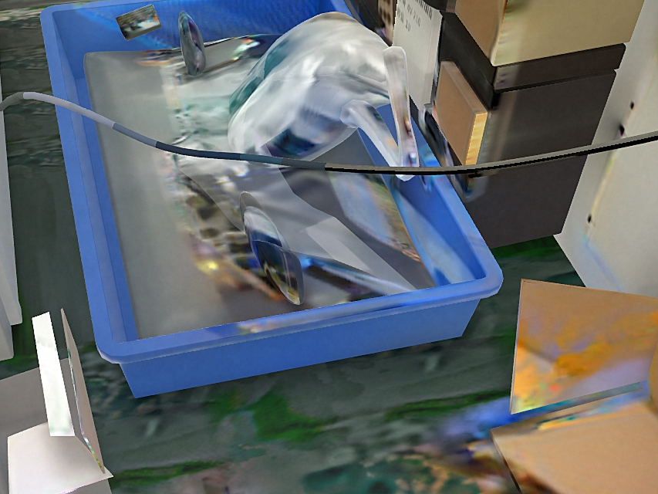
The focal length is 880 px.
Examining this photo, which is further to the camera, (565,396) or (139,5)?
(139,5)

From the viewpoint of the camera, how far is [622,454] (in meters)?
0.633

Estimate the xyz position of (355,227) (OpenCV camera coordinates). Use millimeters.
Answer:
(22, -16, 733)

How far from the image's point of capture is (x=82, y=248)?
64.3 centimetres

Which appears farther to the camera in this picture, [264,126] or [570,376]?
[264,126]

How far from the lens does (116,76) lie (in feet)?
2.731

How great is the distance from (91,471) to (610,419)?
14.55 inches

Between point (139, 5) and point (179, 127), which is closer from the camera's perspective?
point (179, 127)

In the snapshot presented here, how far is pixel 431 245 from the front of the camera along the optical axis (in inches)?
28.72

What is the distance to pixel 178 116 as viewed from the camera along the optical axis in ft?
2.606

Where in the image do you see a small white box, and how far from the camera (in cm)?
(53, 459), 55.2 cm

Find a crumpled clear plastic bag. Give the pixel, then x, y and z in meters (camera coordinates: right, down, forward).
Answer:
[305,93], at (-0.020, -0.129, 0.742)

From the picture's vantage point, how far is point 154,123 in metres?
0.786

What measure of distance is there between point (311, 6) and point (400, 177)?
29.1 cm

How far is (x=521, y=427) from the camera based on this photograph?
0.644 metres

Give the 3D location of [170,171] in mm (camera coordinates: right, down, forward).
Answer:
(-134, -63, 743)

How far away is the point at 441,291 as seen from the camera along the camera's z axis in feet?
2.072

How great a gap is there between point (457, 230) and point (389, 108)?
0.500 feet

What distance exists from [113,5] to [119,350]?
41.6cm
